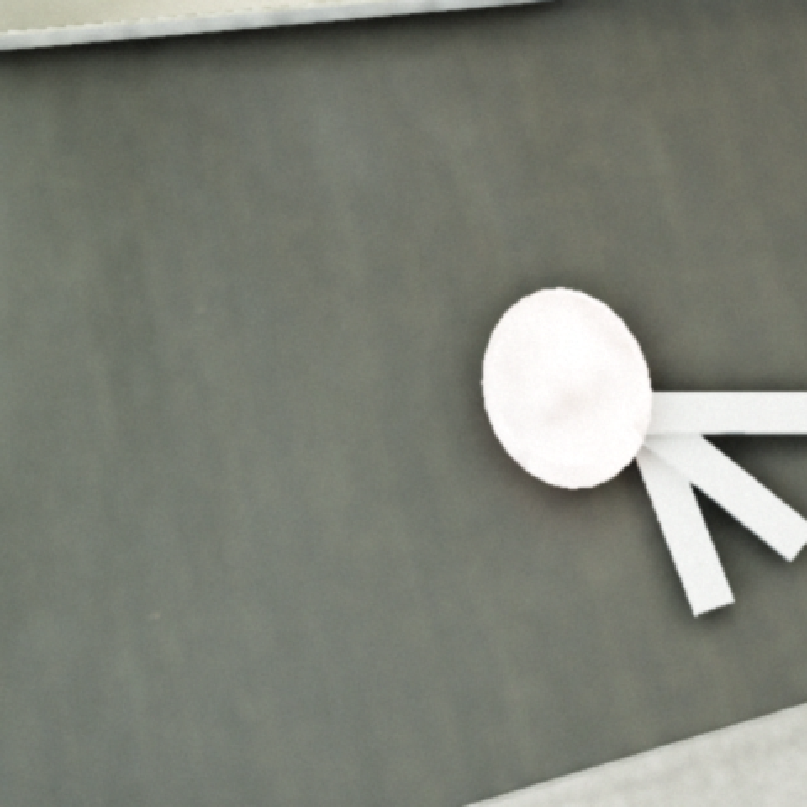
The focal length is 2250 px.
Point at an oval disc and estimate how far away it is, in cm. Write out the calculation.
Pixel: (553, 411)
Endpoints: (484, 395), (801, 516)
Apparent span = sqrt((801 - 484)^2 + (516 - 395)^2) = 339 px
True span: about 9.8 cm
Distance = focal length * true span / apparent span = 2250 * 9.8 / 339 = 65.0 cm
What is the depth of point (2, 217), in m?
0.687
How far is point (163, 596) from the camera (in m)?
0.659
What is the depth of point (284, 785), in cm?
64.5
